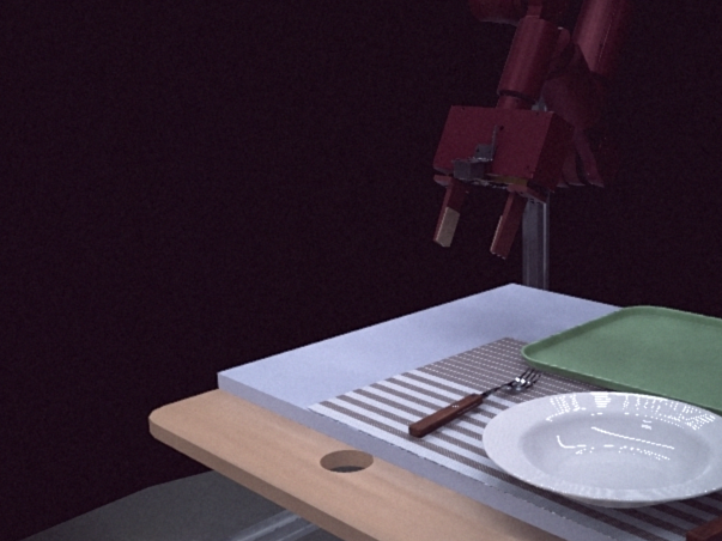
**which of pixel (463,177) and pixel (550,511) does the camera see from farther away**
pixel (463,177)

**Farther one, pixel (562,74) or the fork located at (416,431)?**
pixel (562,74)

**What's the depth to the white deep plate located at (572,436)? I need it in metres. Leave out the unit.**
0.929

